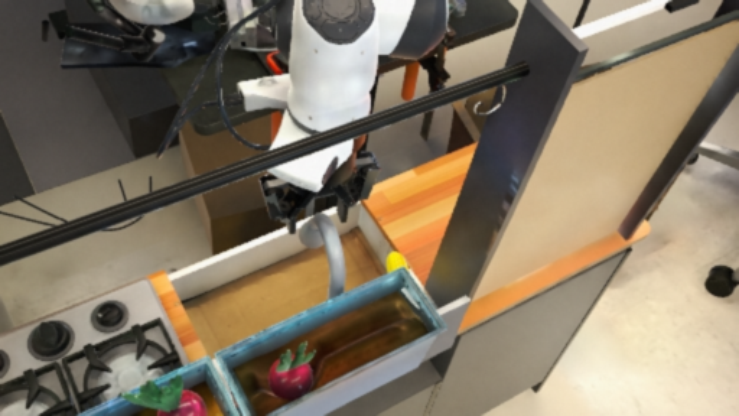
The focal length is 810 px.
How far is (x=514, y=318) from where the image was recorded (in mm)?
1244

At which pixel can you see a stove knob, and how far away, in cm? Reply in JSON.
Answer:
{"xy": [110, 318], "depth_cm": 108.5}

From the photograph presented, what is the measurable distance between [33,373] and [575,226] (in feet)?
2.495

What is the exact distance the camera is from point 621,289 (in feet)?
6.312

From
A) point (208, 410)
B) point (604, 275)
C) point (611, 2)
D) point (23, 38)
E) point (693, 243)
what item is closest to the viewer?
point (208, 410)

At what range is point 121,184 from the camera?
6.360 ft

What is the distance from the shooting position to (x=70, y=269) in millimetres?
1786

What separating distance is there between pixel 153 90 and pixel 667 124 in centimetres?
127.2

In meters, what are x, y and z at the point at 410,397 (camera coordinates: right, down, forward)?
(0.065, 0.299, 1.272)

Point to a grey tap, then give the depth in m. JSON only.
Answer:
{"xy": [321, 228], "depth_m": 0.982}

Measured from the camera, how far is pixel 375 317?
0.999m

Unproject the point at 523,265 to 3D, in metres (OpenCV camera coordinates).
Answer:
(0.225, 0.083, 1.181)

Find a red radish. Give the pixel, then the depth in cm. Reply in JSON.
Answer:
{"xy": [298, 377], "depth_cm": 91.8}

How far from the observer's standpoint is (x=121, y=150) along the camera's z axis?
199.4 centimetres

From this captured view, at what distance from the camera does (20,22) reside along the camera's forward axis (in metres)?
2.217

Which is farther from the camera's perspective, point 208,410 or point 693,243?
point 693,243

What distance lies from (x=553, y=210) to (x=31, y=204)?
1.300 m

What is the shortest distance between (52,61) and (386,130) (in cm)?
90.5

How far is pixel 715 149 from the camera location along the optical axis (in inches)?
81.65

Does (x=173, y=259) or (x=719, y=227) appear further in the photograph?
(x=719, y=227)
